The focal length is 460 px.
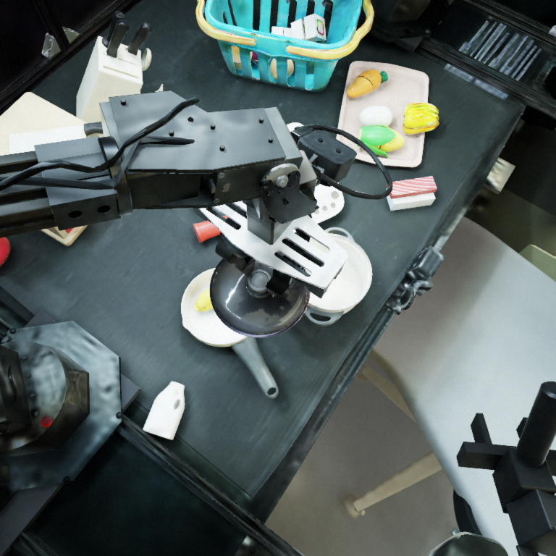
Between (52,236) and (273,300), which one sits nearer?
(273,300)

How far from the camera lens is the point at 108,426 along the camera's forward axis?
583 mm

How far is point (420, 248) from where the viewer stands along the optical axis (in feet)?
2.389

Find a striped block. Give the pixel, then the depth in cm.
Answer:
[398,187], 73.2 cm

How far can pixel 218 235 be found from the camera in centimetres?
72.4

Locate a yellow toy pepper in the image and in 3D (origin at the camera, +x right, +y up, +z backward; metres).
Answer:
(412, 114), at (0.226, 0.276, -0.772)

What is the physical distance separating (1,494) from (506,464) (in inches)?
22.27

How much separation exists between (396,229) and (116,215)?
0.551m

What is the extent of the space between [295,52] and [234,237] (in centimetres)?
44.5

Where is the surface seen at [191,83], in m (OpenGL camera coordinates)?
(-0.158, 0.355, -0.840)

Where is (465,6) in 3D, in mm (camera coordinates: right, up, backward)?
(386, 560, -947)

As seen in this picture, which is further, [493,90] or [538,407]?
[493,90]

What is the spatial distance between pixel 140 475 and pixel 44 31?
75.4 cm

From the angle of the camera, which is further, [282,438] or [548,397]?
[282,438]

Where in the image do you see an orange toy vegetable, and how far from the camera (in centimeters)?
(381, 76), 82.4 centimeters

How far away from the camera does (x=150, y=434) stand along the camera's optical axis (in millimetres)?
611

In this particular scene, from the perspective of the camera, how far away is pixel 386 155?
2.544 feet

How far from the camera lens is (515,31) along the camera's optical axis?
0.924 m

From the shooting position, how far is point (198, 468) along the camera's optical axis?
1.960ft

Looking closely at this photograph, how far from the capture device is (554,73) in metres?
0.997
